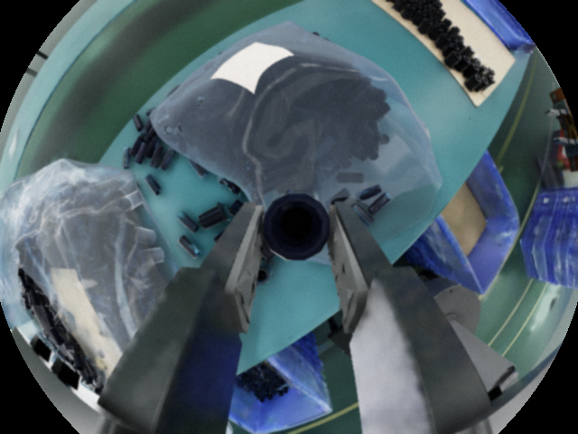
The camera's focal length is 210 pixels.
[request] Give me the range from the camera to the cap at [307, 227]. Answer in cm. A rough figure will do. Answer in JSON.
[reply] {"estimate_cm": 9}
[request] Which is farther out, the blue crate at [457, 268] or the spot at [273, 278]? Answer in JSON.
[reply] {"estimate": "blue crate at [457, 268]"}
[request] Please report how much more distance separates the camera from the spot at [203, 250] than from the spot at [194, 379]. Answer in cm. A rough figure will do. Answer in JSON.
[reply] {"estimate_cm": 23}
